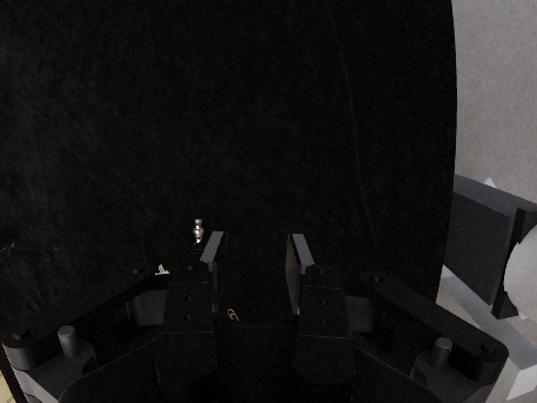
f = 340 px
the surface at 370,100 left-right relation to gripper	right
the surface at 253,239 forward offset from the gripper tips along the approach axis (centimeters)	21.5
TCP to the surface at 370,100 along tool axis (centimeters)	21.5
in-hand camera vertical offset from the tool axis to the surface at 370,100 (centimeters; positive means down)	-8.4
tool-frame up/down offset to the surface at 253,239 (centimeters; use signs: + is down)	7.3
